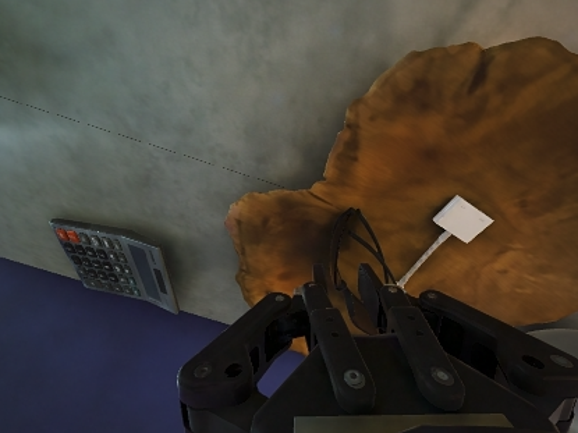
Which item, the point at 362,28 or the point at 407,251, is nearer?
the point at 362,28

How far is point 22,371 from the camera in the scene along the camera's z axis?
11.06 inches

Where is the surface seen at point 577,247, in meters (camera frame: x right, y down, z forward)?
(0.216, 0.023, 0.156)

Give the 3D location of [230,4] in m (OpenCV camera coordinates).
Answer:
(-0.036, -0.139, 0.173)

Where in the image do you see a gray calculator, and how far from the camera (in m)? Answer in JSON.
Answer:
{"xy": [120, 255], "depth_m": 0.283}

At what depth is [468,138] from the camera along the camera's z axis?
144 millimetres

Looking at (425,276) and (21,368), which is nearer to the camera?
(425,276)

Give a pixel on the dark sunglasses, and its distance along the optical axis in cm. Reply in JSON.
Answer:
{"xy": [339, 229], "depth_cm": 18.4}

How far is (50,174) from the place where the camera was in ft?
0.898

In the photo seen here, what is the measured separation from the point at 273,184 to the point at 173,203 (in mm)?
110

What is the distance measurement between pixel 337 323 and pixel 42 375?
0.370 meters

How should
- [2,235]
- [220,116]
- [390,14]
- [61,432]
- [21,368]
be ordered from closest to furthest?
1. [390,14]
2. [220,116]
3. [61,432]
4. [21,368]
5. [2,235]

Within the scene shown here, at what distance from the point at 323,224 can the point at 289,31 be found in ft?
0.457

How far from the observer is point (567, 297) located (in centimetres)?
16.5

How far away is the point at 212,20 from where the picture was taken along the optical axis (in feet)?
0.587

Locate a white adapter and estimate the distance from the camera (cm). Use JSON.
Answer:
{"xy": [456, 213], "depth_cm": 17.8}

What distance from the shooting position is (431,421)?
5.4 centimetres

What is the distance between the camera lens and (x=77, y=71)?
0.713ft

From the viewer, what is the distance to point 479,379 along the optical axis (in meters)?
0.067

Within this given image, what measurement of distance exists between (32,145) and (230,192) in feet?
0.645
